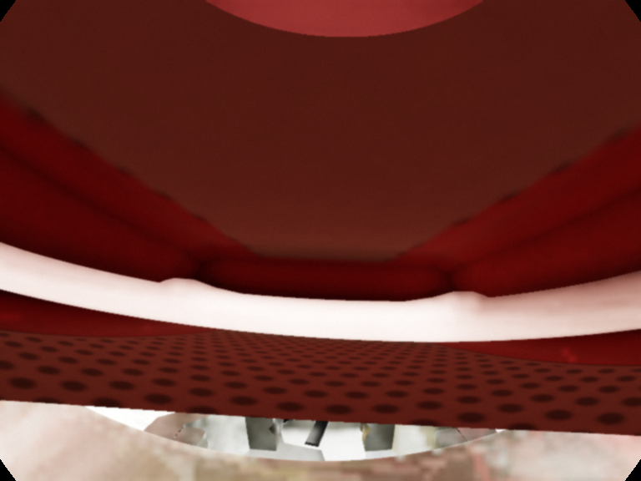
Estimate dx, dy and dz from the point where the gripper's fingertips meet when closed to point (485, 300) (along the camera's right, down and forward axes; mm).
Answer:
(40, -39, -24)

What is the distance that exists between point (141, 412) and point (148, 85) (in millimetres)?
119

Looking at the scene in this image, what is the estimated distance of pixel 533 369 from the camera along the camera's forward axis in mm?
20

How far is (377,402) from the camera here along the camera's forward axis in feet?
0.058

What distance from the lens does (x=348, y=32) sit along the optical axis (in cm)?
7.6

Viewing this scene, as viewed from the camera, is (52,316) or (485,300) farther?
(485,300)

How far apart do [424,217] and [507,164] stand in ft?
0.064

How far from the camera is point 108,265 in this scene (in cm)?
4.0

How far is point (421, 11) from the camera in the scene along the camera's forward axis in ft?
0.206

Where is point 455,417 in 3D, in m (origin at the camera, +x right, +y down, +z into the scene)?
(0.009, 0.011, 0.013)

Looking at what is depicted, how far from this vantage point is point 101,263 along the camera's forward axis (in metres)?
0.038

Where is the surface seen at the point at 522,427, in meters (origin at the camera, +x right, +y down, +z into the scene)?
(0.012, 0.011, 0.009)

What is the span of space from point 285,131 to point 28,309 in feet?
0.123

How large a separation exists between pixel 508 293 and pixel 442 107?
5.0 centimetres

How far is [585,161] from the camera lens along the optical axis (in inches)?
0.76

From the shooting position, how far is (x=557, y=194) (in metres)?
0.027

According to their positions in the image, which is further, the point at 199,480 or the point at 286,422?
the point at 286,422

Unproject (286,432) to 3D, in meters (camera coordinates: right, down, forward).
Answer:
(-0.012, 0.066, 0.074)

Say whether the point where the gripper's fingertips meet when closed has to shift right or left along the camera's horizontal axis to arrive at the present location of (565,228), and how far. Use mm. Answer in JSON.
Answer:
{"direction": "right", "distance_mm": 40}

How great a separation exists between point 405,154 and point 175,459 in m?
0.051

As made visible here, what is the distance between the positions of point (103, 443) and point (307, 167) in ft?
0.174

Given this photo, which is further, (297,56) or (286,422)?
(286,422)

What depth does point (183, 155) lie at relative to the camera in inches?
1.05

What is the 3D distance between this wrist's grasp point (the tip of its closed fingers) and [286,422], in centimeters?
1.5
